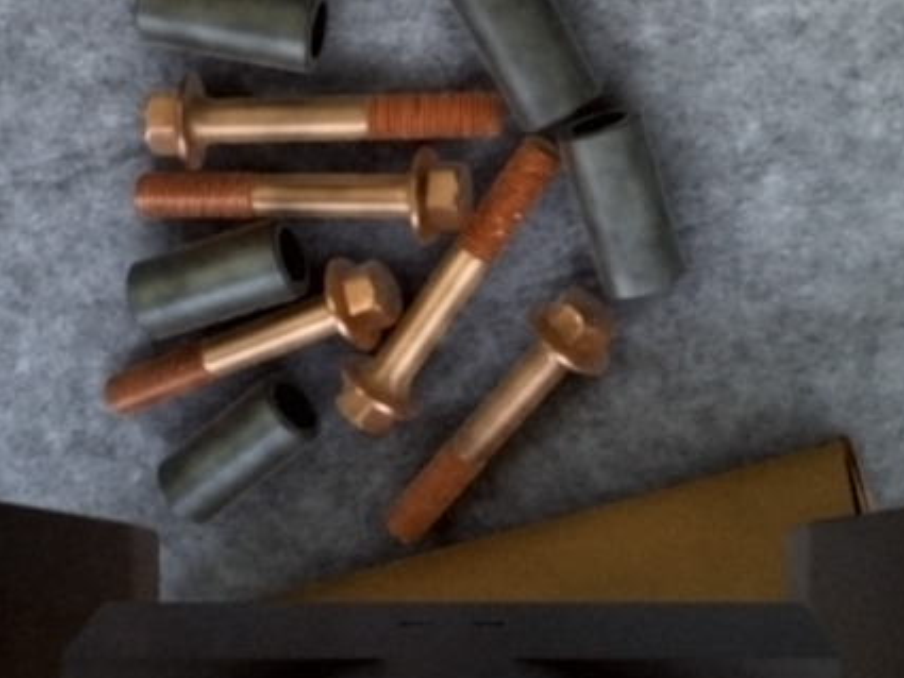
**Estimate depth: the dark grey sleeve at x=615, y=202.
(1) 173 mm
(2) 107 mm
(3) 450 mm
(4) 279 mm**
4

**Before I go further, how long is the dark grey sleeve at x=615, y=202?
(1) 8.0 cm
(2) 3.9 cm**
2

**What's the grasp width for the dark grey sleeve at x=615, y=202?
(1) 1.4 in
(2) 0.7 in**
2

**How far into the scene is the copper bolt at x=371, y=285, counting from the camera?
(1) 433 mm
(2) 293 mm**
2

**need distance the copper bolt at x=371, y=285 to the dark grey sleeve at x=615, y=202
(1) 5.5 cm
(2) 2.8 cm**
1

